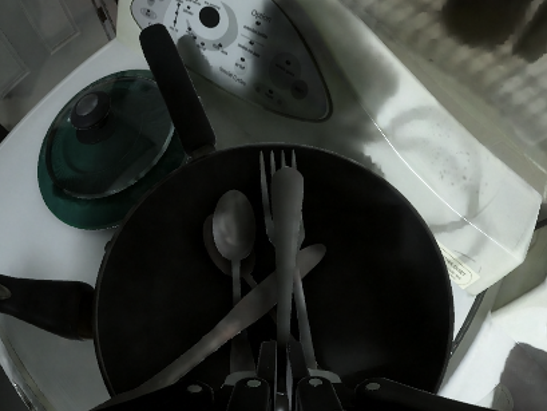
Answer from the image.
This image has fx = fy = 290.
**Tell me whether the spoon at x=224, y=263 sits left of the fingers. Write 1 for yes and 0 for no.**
1

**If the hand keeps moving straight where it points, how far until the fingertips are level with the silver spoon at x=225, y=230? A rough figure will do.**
The fingertips would draw even with the silver spoon at x=225, y=230 after a forward move of 6 cm.

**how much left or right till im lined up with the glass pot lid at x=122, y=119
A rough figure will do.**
Relative to the jaws, the side-to-side position of the glass pot lid at x=122, y=119 is 18 cm to the left.

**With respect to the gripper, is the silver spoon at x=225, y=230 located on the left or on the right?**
To center on the silver spoon at x=225, y=230, the arm must translate left.

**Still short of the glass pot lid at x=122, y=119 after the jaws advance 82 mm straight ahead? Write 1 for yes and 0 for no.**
1

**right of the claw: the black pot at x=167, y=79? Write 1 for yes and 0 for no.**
0

